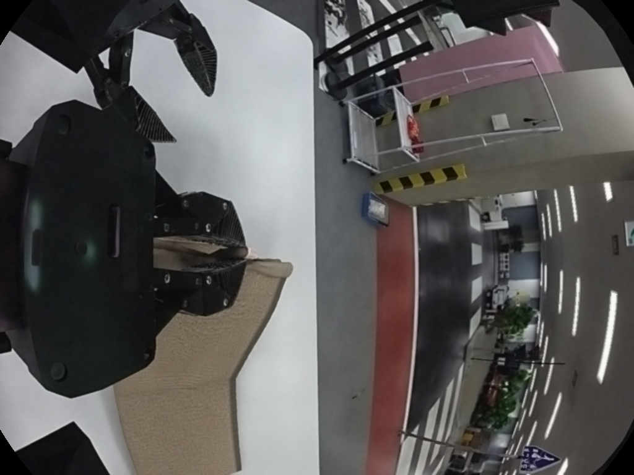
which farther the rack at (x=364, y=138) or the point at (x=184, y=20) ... rack at (x=364, y=138)
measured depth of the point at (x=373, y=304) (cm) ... 202
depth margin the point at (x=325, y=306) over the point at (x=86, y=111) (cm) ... 157
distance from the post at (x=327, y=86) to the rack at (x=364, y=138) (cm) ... 52
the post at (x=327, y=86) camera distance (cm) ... 177
